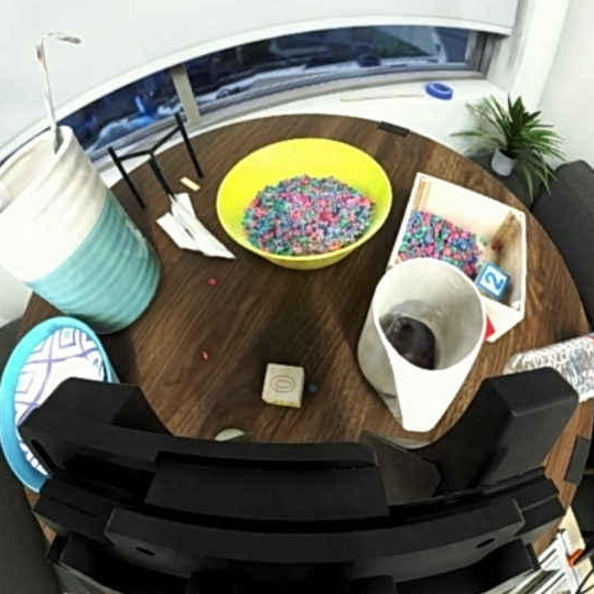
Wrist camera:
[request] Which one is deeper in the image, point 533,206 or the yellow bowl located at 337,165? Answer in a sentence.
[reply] Point 533,206 is farther.
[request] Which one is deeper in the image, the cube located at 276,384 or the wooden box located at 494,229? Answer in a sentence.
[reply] The wooden box is farther.
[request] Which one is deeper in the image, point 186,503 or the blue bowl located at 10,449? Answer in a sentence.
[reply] The blue bowl located at 10,449 is farther.
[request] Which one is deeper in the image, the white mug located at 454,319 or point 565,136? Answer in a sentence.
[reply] Point 565,136 is farther.
